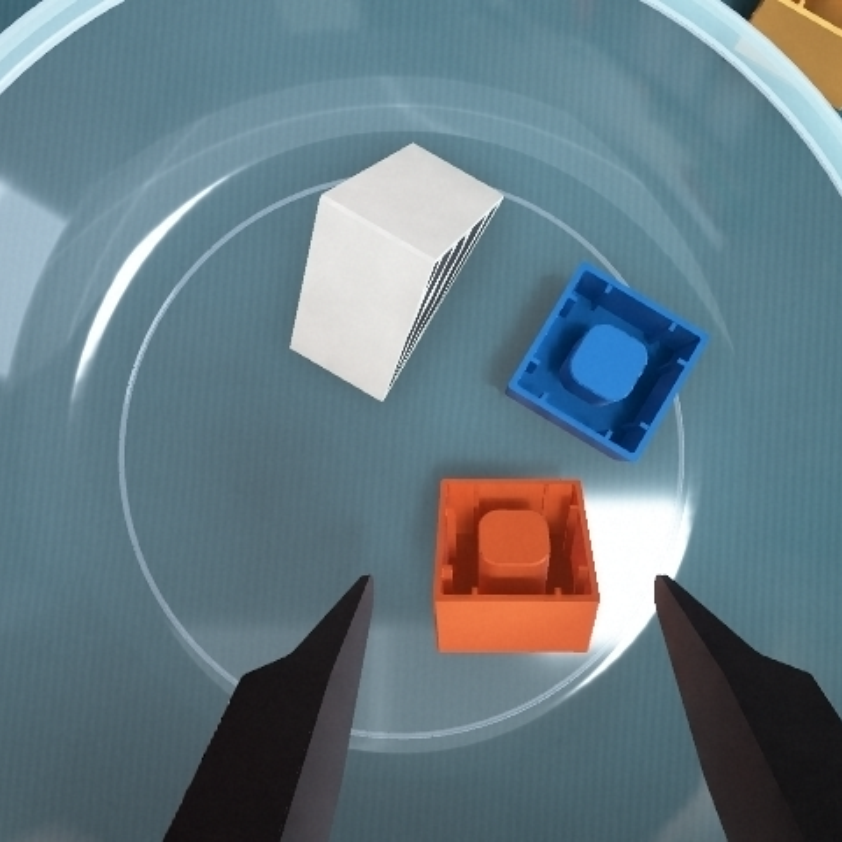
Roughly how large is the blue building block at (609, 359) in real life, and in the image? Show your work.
True size ≈ 3.3 cm
Opposite edges: (567, 431), (646, 298)
Size in pixels = sqrt((646 - 567)^2 + (431 - 298)^2) = 155 px
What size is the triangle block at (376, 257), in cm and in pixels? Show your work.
True size ≈ 6.0 cm
Opposite edges: (314, 362), (436, 156)
Size in pixels = sqrt((436 - 314)^2 + (362 - 156)^2) = 239 px
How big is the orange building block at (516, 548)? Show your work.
True size ≈ 3.7 cm
Opposite edges: (516, 479), (516, 652)
Size in pixels = 652 - 479 = 173 px
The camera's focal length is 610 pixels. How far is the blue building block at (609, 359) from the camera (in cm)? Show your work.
Distance from the camera = focal length * true size / size in pixels = 610 * 3.3 / 155 = 13.0 cm
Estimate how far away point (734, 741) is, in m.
0.082
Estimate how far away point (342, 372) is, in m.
0.152
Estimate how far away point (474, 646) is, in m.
0.126
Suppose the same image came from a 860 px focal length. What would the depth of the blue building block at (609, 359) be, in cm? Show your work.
Distance from the camera = focal length * true size / size in pixels = 860 * 3.3 / 155 = 18.3 cm
